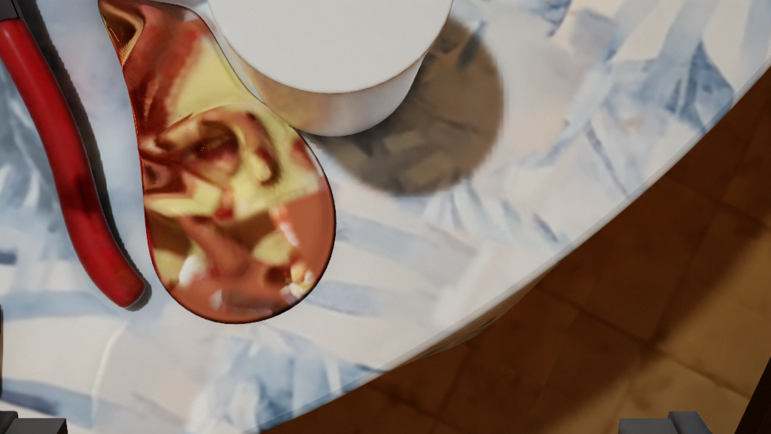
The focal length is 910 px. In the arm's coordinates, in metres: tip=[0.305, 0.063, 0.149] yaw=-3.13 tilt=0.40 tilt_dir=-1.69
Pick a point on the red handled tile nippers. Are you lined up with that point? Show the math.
Red handled tile nippers: at (22, 71)
Going straight down, the gripper lands at: (341, 316)
Error right in the image ≈ -0.118 m
Error up in the image ≈ 0.094 m
Image right, in the arm's axes = (cos(yaw), sin(yaw)) = (cos(-3.13), sin(-3.13)) = (-1.000, -0.012)
Image up, in the arm's axes = (-sin(yaw), cos(yaw)) = (0.012, -1.000)
Move = error right · image right + error up · image up = -0.118 · (-1.000, -0.012) + 0.094 · (0.012, -1.000) = (0.119, -0.093) m
New position = tip + move = (0.305, 0.063) + (0.119, -0.093) = (0.424, -0.030) m
Length of the move = √(0.119² + (-0.093)²) = 0.151 m
Lined up (within 0.02 m)? 0.151 ≥ 0.02, so no
